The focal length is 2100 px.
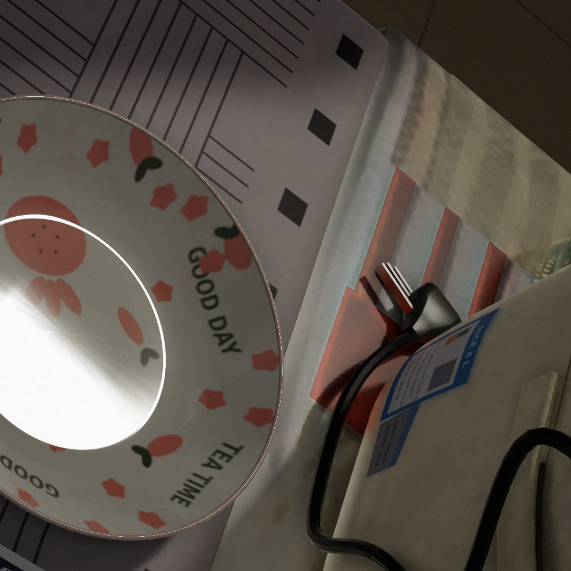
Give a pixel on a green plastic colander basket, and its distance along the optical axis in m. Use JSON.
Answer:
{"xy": [569, 251], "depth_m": 1.106}

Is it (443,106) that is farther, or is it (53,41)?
(443,106)

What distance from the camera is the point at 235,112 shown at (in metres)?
1.019

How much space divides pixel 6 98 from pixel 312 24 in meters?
0.240

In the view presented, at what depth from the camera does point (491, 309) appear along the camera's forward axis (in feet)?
3.096

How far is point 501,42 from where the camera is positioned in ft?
8.217

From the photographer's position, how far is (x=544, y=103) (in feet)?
8.242

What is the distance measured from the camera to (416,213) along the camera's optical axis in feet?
3.536

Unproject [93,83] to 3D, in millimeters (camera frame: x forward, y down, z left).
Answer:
(967, -93, 89)

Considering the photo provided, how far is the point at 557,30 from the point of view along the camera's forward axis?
8.481 ft

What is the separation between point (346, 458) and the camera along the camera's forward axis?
0.984 meters

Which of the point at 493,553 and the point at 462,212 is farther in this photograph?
the point at 462,212

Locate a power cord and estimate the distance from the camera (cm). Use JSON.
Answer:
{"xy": [424, 309], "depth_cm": 102.8}

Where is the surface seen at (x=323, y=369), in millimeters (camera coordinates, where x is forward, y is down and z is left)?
(996, 40, -18)

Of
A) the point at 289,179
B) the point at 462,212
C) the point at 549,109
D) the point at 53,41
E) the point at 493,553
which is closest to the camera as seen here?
the point at 493,553

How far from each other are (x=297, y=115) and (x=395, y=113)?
7.2 centimetres

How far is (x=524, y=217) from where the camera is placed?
113.1cm

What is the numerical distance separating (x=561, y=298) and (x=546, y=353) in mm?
31

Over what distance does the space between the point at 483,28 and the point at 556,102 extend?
5.12 inches
